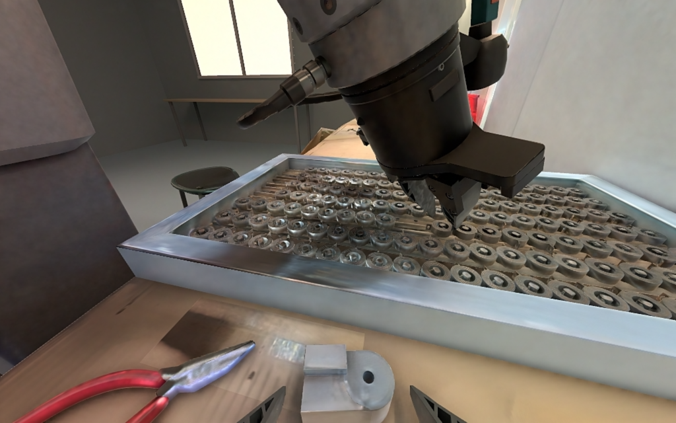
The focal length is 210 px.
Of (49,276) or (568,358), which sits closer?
(568,358)

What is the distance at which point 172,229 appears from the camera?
0.649ft

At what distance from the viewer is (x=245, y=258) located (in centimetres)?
16.5

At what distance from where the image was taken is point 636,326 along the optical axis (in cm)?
11.8

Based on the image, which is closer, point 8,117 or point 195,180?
point 8,117

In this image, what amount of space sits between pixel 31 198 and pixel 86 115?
0.080 m

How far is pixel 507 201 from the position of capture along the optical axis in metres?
0.268

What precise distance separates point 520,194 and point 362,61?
0.305m

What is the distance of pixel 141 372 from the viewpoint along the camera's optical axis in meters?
0.122

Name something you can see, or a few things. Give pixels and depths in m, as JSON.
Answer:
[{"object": "red handled pliers", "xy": [209, 367], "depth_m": 0.125}, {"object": "steel tray", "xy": [628, 342], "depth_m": 0.110}, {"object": "grey spiral spring", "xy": [626, 254], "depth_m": 0.185}]

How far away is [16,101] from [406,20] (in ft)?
0.825

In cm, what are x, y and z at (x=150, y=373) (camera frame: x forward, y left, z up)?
(12.1, 10.6, -9.2)

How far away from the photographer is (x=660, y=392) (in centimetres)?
11.7

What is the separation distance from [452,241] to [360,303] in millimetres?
113

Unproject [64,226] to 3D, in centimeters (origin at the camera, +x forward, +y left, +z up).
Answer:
(18.4, 23.5, -1.3)

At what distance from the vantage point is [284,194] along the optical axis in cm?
28.6

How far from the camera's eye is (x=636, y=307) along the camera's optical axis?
0.140m

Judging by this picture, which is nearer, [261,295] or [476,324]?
[476,324]
